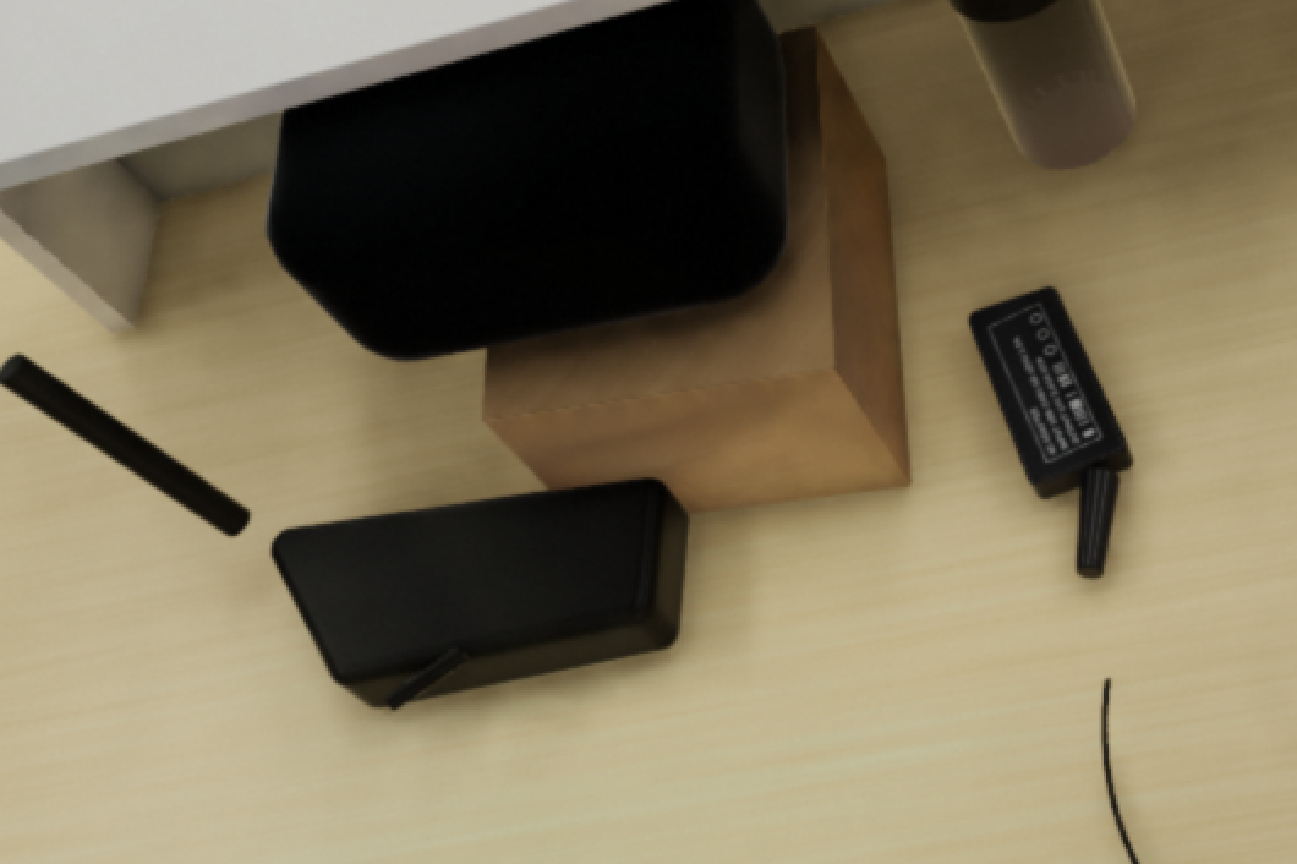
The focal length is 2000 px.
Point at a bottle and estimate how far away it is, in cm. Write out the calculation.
Position in the image: (1043, 62)
Edge pixels: (996, 100), (1115, 51)
Span in pixels = sqrt((1115 - 996)^2 + (100 - 51)^2) = 129 px
Real span: about 6.2 cm
Depth = focal length * real span / span in pixels = 2000 * 6.2 / 129 = 96.1 cm
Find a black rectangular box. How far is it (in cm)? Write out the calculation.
Position in the image: (539, 595)
Edge pixels: (304, 624), (687, 567)
Span in pixels = sqrt((687 - 304)^2 + (624 - 567)^2) = 387 px
Real span: about 18.4 cm
Depth = focal length * real span / span in pixels = 2000 * 18.4 / 387 = 95.1 cm
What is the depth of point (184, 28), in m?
0.89
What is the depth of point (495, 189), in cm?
82.1
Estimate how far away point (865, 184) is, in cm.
98.3
